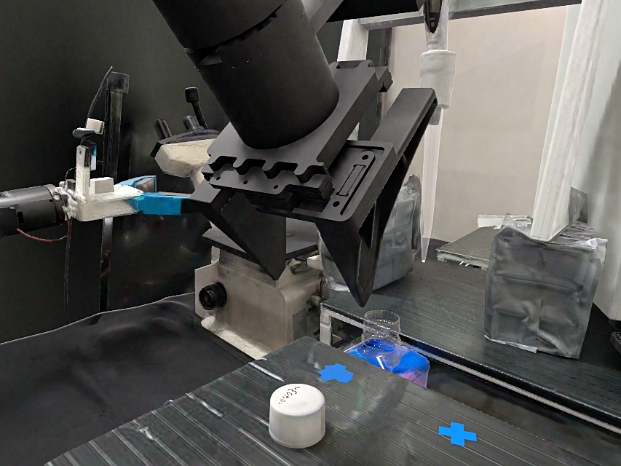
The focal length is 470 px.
From the camera, the spot at column 194, row 321 is more distant than the spot at column 400, row 395 by 47 centimeters.
Between the spot at column 388, row 273 and the spot at column 331, row 445, the lens is nearest to the spot at column 331, row 445.
Out of the white bottle cap at column 290, row 428 and the spot at column 286, row 366, the one further from the camera is the spot at column 286, row 366.
The camera is separated from the spot at column 314, row 333 by 73 centimeters.
From the viewpoint of this photo, the spot at column 197, row 196 is 27 centimeters away.
